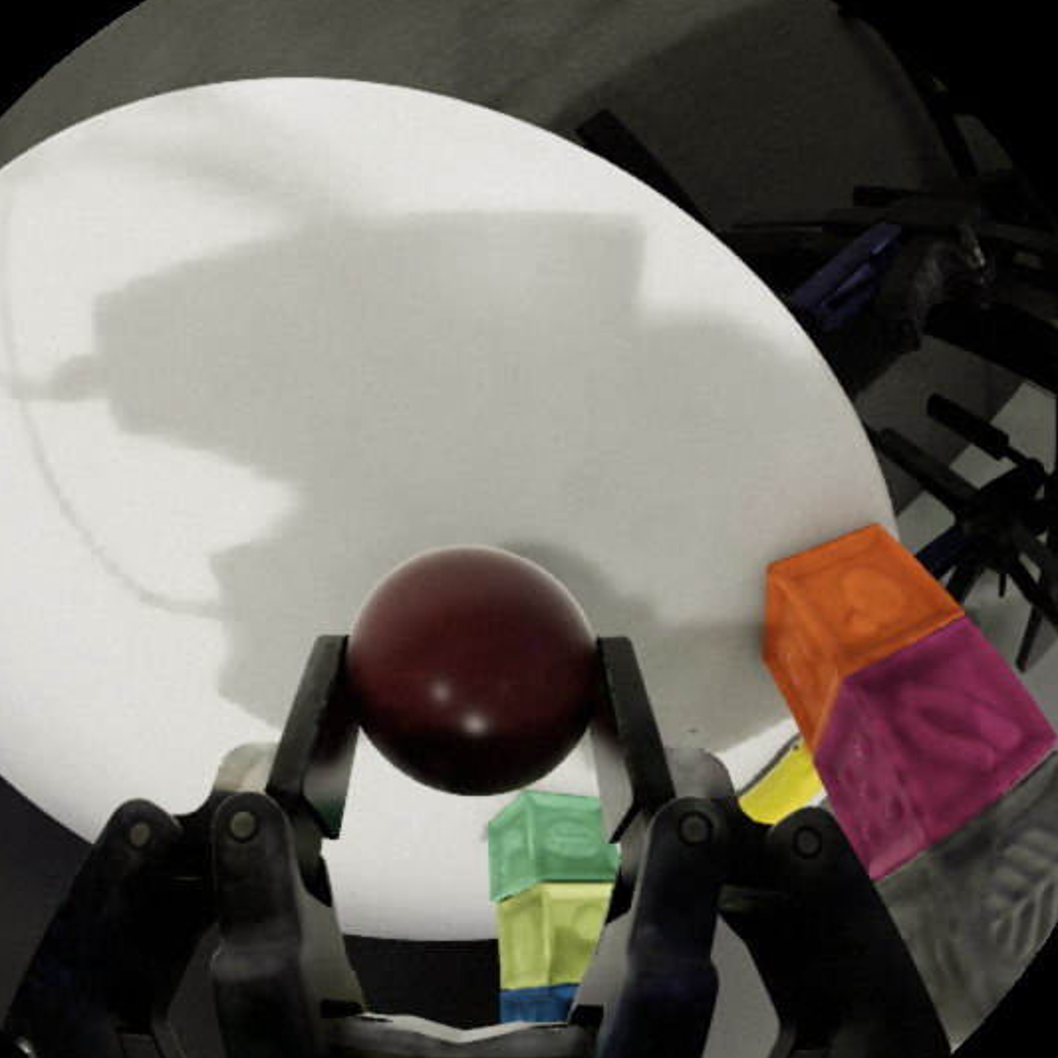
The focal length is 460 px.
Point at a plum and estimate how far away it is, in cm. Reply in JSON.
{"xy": [517, 693], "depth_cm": 7.3}
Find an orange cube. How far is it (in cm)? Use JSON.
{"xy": [834, 582], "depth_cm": 12.4}
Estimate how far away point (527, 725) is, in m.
0.074
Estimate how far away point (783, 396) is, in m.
0.105
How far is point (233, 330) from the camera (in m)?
0.092
